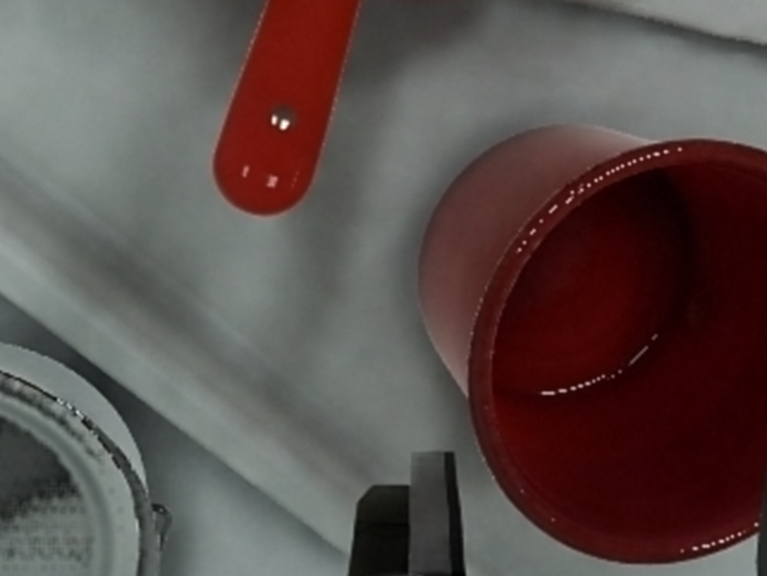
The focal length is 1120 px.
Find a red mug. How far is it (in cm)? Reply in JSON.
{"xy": [713, 331], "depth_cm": 29.6}
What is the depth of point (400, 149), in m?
0.291
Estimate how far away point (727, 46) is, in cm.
30.3
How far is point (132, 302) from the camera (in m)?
0.275
